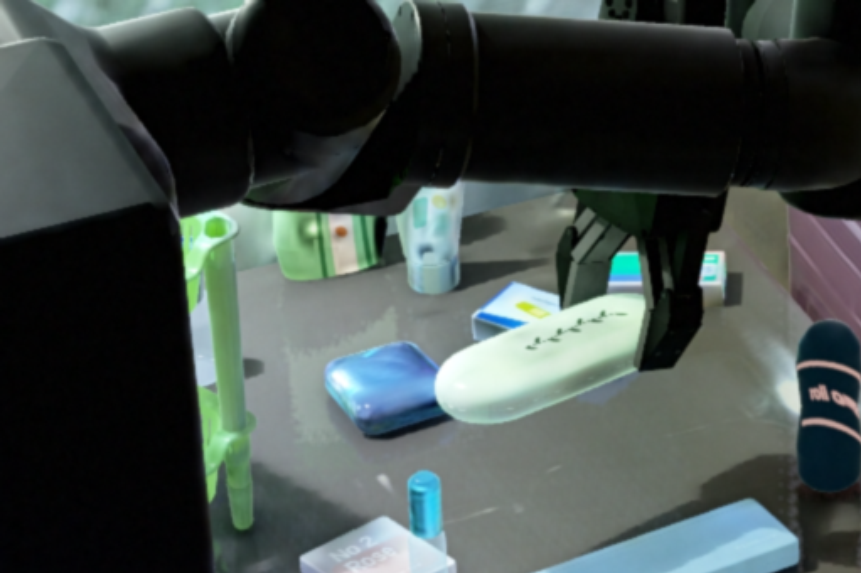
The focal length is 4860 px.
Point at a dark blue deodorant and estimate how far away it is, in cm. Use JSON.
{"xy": [828, 364], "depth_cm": 290.1}
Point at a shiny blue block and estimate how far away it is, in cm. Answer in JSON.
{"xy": [396, 395], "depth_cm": 302.0}
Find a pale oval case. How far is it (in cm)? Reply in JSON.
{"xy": [578, 364], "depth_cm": 284.2}
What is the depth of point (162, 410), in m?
2.05
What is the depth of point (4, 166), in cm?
203.9
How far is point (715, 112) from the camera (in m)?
2.40
